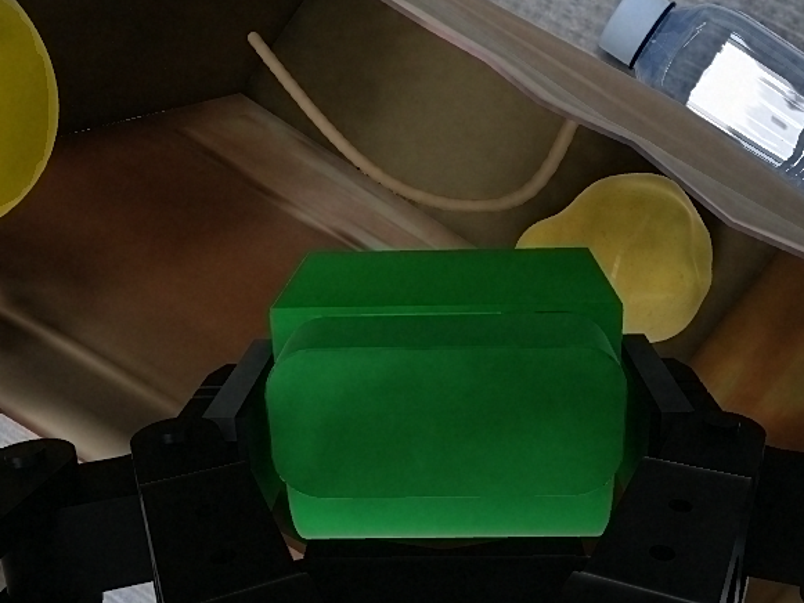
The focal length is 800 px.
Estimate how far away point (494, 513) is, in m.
0.151
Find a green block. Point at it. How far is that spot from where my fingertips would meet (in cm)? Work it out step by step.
Where the fingertips would meet: at (448, 386), depth ≈ 15.6 cm
Green block: at (374, 430), depth ≈ 12.7 cm
Forward = object depth − fingertip depth = 12.7 − 15.6 = -2.9 cm
Right of the fingertips ≈ -1.2 cm
Down from the fingertips ≈ 0.5 cm
Straight-line distance = √(forward² + right² + down²) = √((-2.9)² + (-1.2)² + 0.5²) = 3.2 cm
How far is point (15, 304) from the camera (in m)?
0.221
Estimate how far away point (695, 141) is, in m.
0.272
